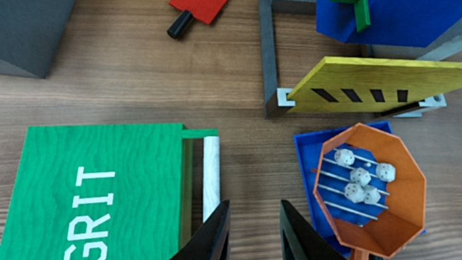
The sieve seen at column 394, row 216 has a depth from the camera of 0.24m.
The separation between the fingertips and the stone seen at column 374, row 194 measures 0.21m.
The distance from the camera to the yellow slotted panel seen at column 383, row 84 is 0.18m.
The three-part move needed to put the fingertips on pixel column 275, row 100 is 0.03m right, 0.02m up and 0.14m forward.
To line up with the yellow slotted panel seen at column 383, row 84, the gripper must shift right.
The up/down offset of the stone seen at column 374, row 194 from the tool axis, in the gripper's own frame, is 0.09m down.
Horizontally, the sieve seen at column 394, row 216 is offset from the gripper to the right.
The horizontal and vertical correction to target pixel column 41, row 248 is 0.16m left and 0.07m down.
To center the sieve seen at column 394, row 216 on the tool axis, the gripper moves 0.18m right and 0.12m down.
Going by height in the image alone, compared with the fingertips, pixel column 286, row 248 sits lower.
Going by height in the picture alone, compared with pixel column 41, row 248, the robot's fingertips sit higher.
